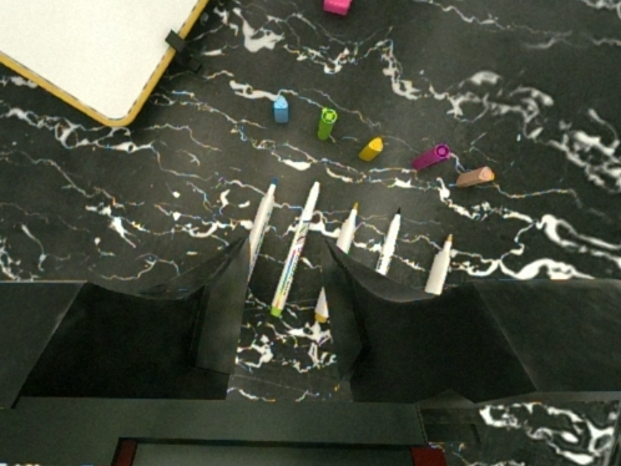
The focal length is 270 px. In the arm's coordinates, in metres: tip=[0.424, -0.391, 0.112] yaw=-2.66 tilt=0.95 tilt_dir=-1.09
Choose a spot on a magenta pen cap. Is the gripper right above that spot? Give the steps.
Magenta pen cap: pixel (440, 150)
Where the gripper would land: (287, 233)
Gap right in the image ≈ 0.124 m
Gap up in the image ≈ 0.065 m
Image right, in the arm's axes = (cos(yaw), sin(yaw)) = (cos(-2.66), sin(-2.66)) = (-0.886, -0.463)
Image up, in the arm's axes = (-sin(yaw), cos(yaw)) = (0.463, -0.886)
Move = gap right × image right + gap up × image up = 0.124 × (-0.886, -0.463) + 0.065 × (0.463, -0.886) = (-0.080, -0.115) m
Target = tip + move = (0.424, -0.391) + (-0.080, -0.115) = (0.344, -0.506) m
Length of the move = √((-0.080)² + (-0.115)²) = 0.140 m
Lined up (within 0.02 m)? 0.140 ≥ 0.02, so no
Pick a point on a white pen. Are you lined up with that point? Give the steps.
White pen: pixel (434, 283)
Where the gripper would land: (287, 233)
Gap right in the image ≈ 0.131 m
Gap up in the image ≈ -0.047 m
Image right, in the arm's axes = (cos(yaw), sin(yaw)) = (cos(-2.66), sin(-2.66)) = (-0.886, -0.463)
Image up, in the arm's axes = (-sin(yaw), cos(yaw)) = (0.463, -0.886)
Move = gap right × image right + gap up × image up = 0.131 × (-0.886, -0.463) + (-0.047) × (0.463, -0.886) = (-0.138, -0.019) m
Target = tip + move = (0.424, -0.391) + (-0.138, -0.019) = (0.286, -0.410) m
Length of the move = √((-0.138)² + (-0.019)²) = 0.139 m
Lined up (within 0.02 m)? 0.139 ≥ 0.02, so no
